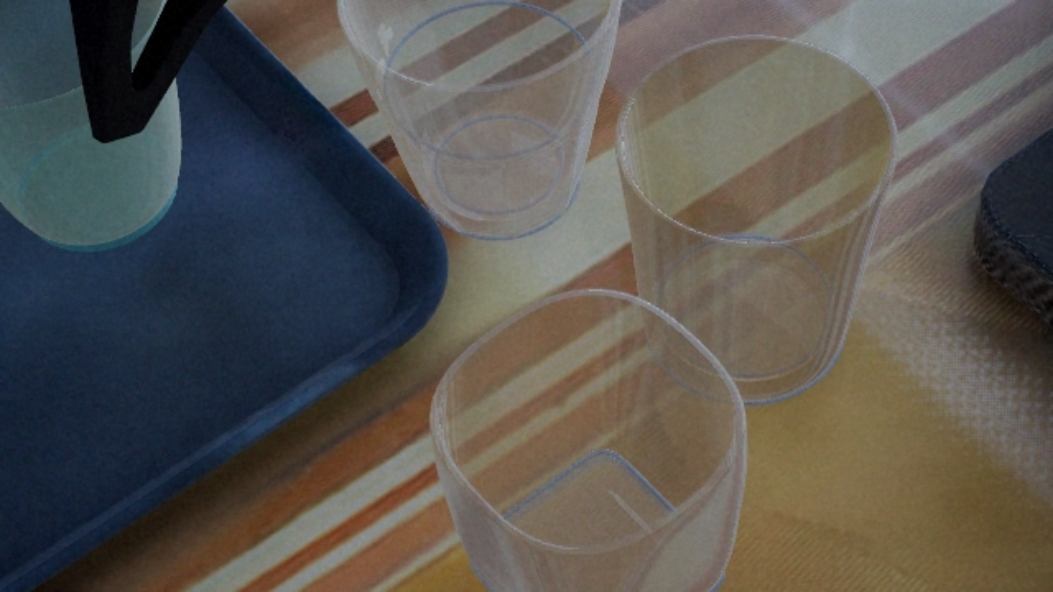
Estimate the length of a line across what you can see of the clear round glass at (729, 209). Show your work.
True size ≈ 6.6 cm
Edges: (620, 178), (870, 251)
Size in the image = sqrt((870 - 620)^2 + (251 - 178)^2) = 260 px
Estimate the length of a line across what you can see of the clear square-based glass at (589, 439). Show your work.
True size ≈ 7.1 cm
Edges: (431, 439), (746, 439)
Size in the image = 746 - 431 = 315 px
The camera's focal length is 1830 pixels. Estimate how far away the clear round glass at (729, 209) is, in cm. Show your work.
Distance from the camera = focal length * true size / size in the image = 1830 * 6.6 / 260 = 46.5 cm
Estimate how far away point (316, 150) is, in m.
0.559
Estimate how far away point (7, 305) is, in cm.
53.8
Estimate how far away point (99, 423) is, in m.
0.512
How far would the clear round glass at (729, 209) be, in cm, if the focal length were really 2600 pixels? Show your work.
Distance from the camera = focal length * true size / size in the image = 2600 * 6.6 / 260 = 66.0 cm
